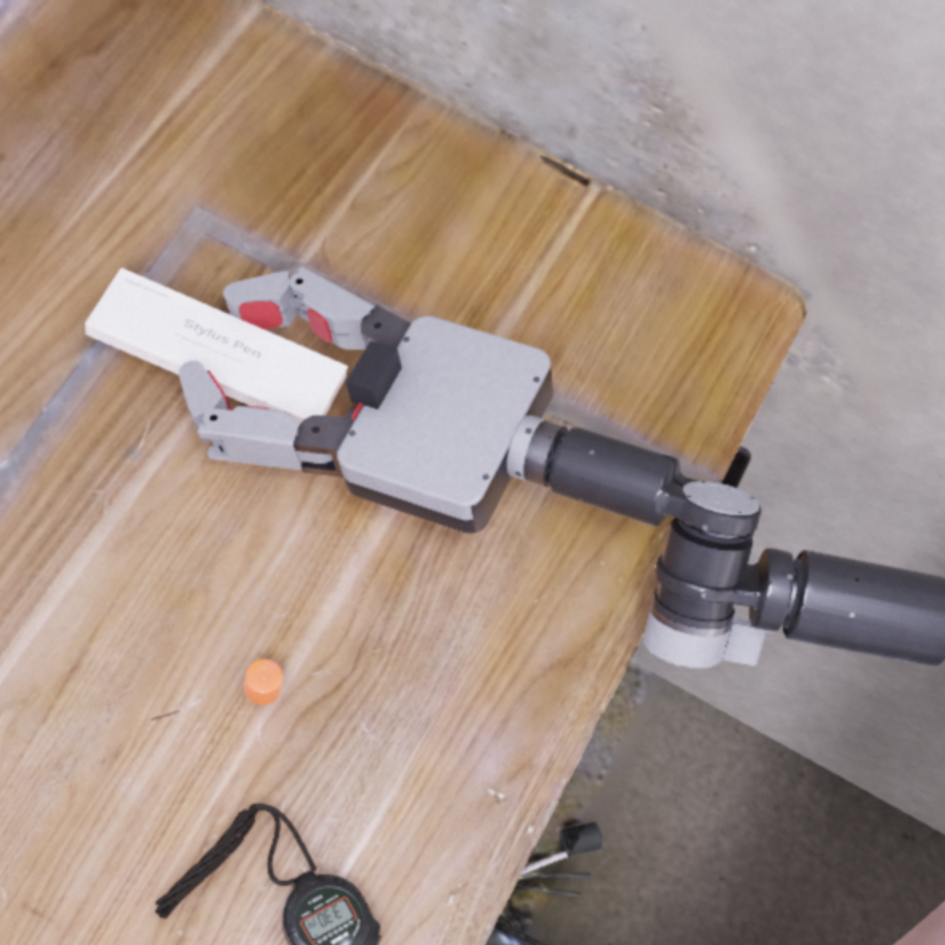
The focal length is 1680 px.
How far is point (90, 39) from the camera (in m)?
1.444
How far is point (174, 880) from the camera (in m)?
1.157
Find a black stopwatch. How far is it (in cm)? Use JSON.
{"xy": [321, 902], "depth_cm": 115.2}
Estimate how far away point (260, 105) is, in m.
1.452
